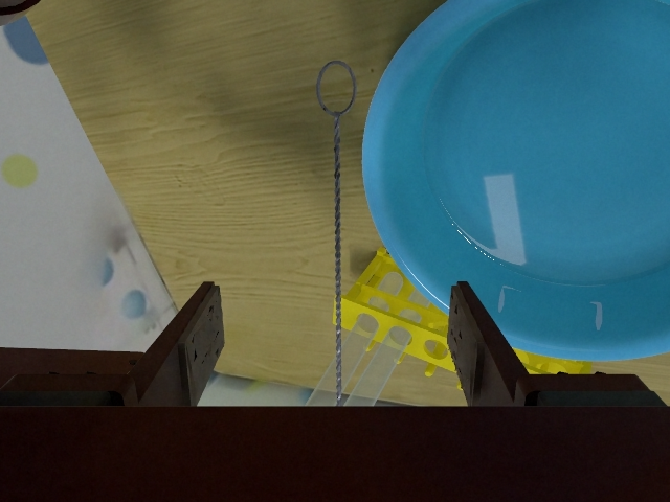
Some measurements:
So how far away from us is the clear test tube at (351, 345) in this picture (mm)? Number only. 432
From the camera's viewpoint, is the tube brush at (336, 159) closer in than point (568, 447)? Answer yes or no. no
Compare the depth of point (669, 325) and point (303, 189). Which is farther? point (303, 189)
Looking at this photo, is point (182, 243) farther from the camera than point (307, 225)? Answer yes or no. yes
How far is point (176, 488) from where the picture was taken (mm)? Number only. 79
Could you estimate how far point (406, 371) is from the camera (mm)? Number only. 606
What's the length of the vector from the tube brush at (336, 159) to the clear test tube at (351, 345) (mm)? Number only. 277
